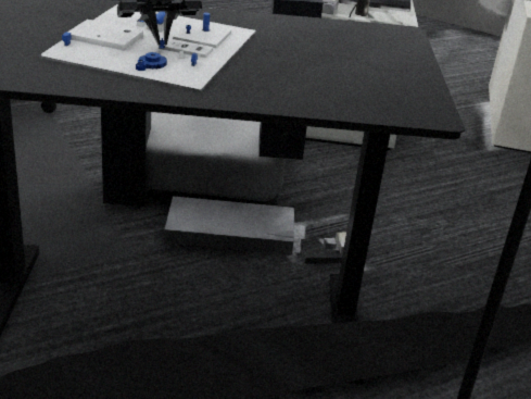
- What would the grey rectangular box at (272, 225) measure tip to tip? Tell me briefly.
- Measured along its longest side, the grey rectangular box at (272, 225) is about 0.40 meters.
